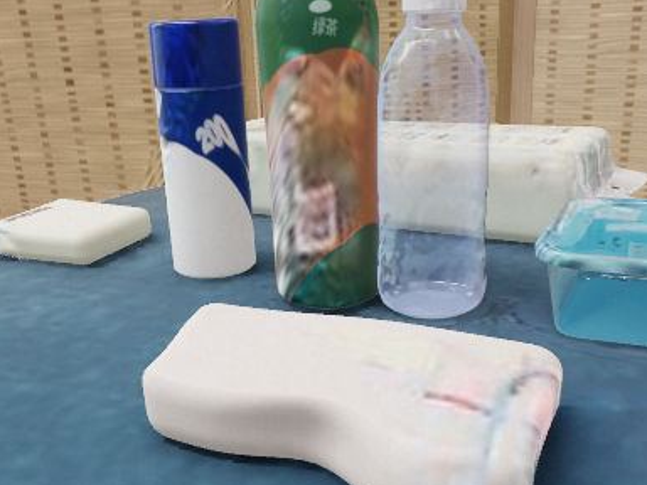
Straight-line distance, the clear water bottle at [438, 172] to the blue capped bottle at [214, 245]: 6 in.
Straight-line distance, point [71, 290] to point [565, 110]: 39 in.
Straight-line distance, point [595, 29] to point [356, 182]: 37 in.
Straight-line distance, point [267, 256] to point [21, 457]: 10 in.
